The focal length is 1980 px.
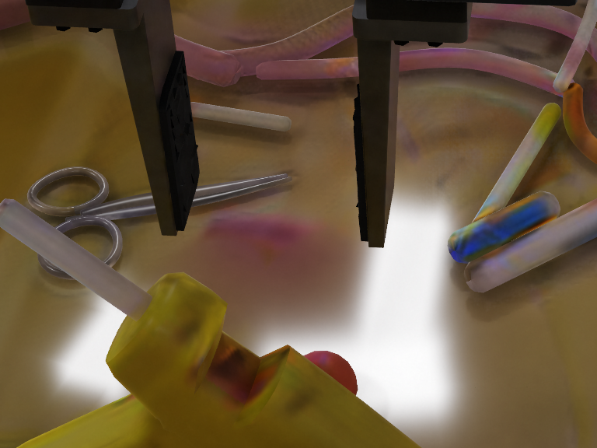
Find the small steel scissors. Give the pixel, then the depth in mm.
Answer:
[105,211], 658 mm

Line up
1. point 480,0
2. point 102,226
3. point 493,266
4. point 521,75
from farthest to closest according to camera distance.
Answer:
1. point 521,75
2. point 102,226
3. point 493,266
4. point 480,0

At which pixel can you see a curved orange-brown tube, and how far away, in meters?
(576,123), 0.674 meters

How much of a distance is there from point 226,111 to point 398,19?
0.236 meters

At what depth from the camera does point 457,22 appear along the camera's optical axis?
18.06 inches

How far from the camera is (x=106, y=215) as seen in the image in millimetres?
657

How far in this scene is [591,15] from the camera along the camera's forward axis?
71.5cm

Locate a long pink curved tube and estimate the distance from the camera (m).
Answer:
(282, 50), 0.712 m

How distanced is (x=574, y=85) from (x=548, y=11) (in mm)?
44

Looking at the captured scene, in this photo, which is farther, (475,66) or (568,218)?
(475,66)

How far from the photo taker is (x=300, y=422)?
482mm

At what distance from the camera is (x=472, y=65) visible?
0.708 meters

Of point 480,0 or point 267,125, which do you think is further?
point 267,125

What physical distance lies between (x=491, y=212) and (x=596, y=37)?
0.102m

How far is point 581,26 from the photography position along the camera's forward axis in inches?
27.98

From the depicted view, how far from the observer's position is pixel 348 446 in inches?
19.12

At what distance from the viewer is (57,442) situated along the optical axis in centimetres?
52.3

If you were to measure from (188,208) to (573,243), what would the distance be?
14.9 centimetres

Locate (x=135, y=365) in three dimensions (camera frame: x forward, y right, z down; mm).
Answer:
(478, -39, 34)

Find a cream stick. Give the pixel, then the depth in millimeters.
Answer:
[232, 115], 691 millimeters

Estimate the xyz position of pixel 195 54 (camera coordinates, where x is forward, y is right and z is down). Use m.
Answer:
(0.709, -0.037, -0.061)
